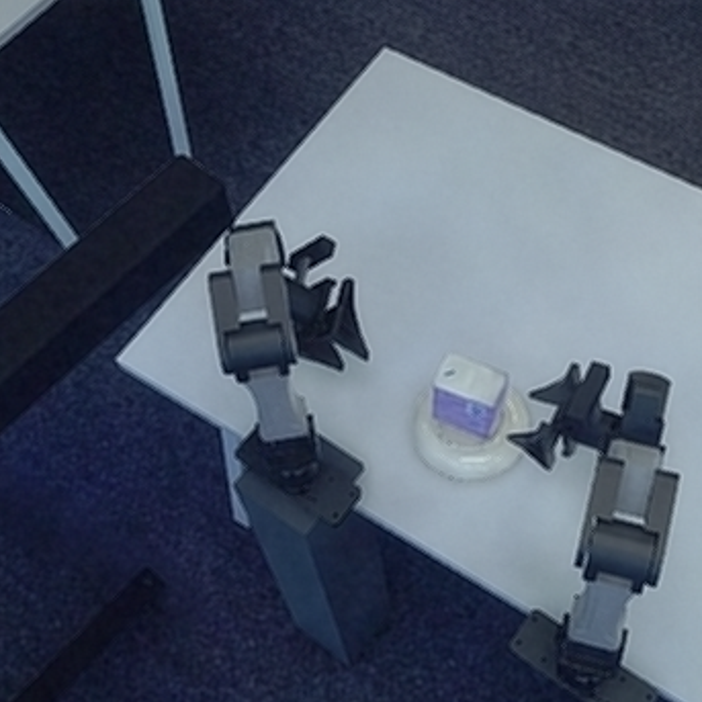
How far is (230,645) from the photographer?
2.404 m

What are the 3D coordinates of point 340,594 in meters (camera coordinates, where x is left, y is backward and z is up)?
(0.017, -2.011, -0.424)

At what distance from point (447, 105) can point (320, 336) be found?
64.3 cm

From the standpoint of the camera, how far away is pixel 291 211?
200.3 centimetres

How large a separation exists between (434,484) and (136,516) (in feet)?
3.402

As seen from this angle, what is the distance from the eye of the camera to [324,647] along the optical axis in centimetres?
238.4

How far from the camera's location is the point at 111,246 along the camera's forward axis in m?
0.643

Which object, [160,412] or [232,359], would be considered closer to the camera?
[232,359]

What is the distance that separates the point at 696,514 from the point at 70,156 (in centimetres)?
203.8

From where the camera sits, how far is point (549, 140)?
2032 mm

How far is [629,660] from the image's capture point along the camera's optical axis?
1581 mm

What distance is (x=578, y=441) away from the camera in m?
1.565

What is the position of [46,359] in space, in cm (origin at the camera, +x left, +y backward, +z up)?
(16.4, -62.5, -0.4)

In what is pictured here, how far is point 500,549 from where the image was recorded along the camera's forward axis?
1.674m

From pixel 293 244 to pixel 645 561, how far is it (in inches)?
37.55

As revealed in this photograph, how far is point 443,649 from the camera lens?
2.359 m

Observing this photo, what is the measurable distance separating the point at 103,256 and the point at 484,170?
144.6 cm

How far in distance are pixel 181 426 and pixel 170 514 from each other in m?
0.214

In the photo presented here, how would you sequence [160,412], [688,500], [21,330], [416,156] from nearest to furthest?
[21,330]
[688,500]
[416,156]
[160,412]

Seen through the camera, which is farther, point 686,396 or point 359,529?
point 359,529

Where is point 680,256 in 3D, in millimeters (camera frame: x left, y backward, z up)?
(-553, -1890, 158)

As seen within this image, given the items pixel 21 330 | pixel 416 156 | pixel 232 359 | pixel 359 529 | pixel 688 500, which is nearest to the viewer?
pixel 21 330

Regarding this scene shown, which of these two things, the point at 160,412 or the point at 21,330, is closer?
the point at 21,330
